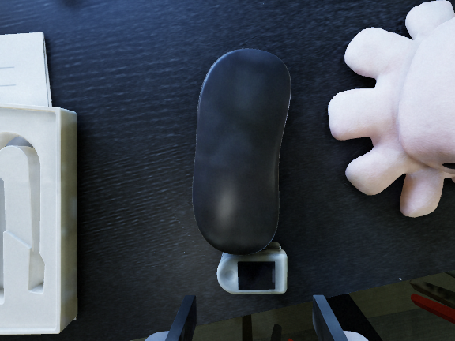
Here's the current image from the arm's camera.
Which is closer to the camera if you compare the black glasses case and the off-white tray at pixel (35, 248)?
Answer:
the black glasses case
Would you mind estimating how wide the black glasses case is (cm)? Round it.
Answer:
7 cm
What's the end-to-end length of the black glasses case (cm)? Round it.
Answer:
16 cm
